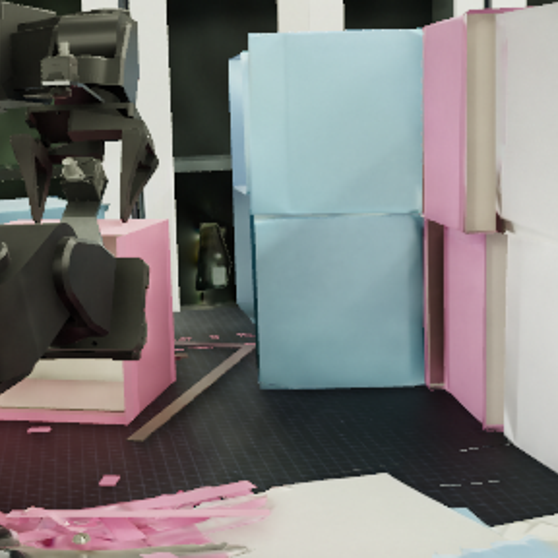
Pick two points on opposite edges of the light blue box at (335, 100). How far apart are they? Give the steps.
Physical size ≈ 15.6 cm
Edges: (334, 31), (337, 212)
Apparent size = sqrt((337 - 334)^2 + (212 - 31)^2) = 181 px
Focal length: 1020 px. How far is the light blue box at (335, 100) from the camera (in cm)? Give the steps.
Depth = focal length * physical size / apparent size = 1020 * 15.6 / 181 = 87.9 cm
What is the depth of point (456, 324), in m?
0.86
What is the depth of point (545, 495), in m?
0.65
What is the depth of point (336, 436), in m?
0.79
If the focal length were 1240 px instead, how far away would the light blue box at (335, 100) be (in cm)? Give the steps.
Depth = focal length * physical size / apparent size = 1240 * 15.6 / 181 = 106.9 cm
